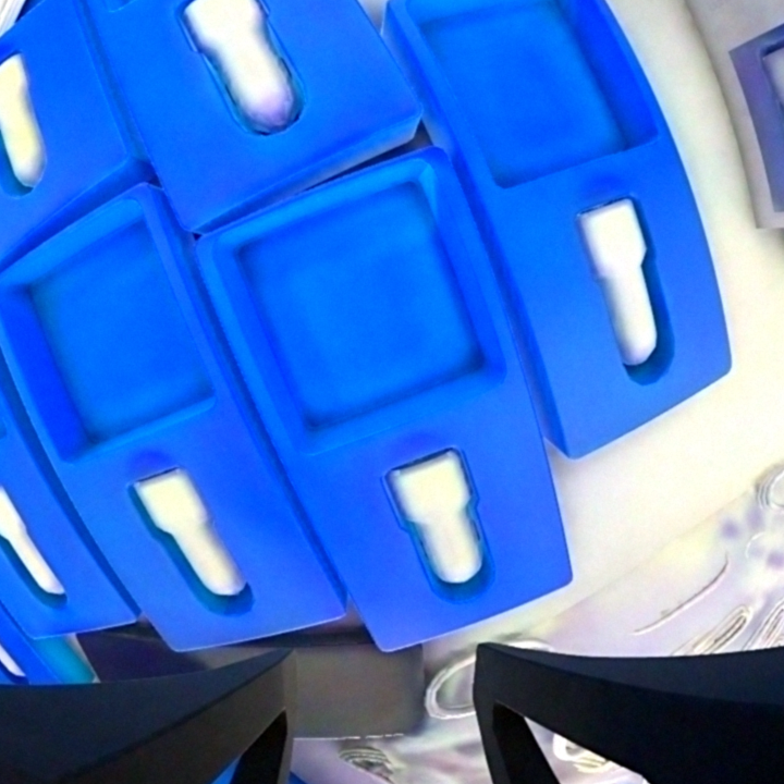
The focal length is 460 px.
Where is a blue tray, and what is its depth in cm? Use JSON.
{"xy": [333, 362], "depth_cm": 15.3}
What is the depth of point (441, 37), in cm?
13.4
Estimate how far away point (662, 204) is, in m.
0.124
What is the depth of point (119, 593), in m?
0.147
